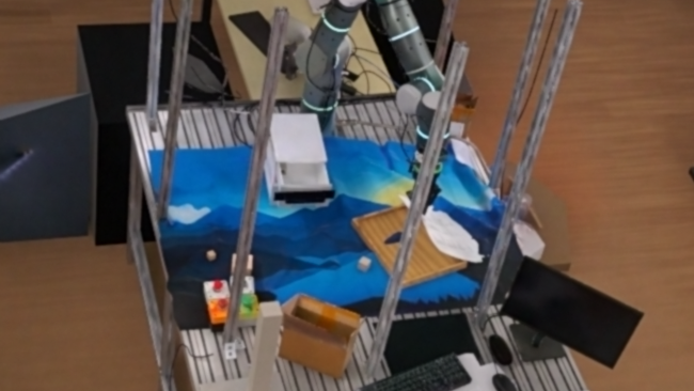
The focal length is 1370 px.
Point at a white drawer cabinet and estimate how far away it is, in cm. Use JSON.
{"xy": [309, 165], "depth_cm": 461.8}
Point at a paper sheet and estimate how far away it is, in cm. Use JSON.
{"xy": [443, 239], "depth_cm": 455.7}
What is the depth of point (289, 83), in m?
5.12
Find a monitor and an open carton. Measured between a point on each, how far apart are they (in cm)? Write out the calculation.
Monitor: at (583, 318), depth ≈ 418.8 cm
Open carton: at (320, 329), depth ≈ 401.6 cm
Gap in the image plane ≈ 79.2 cm
Depth gap = 418.8 - 401.6 = 17.2 cm
Total distance = √(gap in the image plane² + depth gap²) = √(79.2² + 17.2²) = 81.0 cm
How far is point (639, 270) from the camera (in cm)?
581.6
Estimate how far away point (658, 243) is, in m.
5.96
